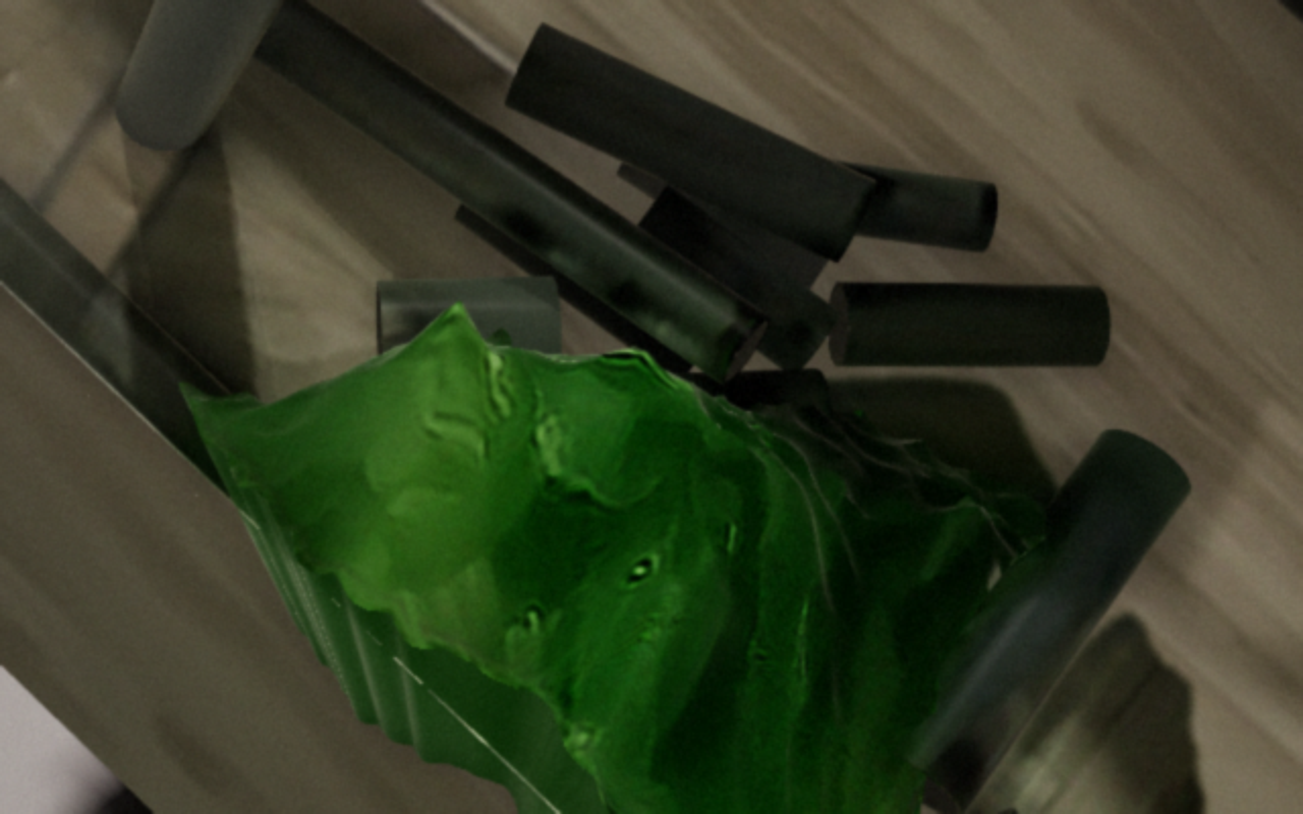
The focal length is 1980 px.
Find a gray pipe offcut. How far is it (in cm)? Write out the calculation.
Pixel: (603, 94)
Edges: (521, 63), (860, 223)
Span in the image = sqrt((860 - 521)**2 + (223 - 63)**2) = 375 px
Real span ~ 12.2 cm
Depth = focal length * real span / span in the image = 1980 * 12.2 / 375 = 64.4 cm
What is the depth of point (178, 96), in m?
0.607
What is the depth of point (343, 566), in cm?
53.6
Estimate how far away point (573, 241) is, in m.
0.624
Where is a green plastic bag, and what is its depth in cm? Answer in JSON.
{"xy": [450, 495], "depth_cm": 54.8}
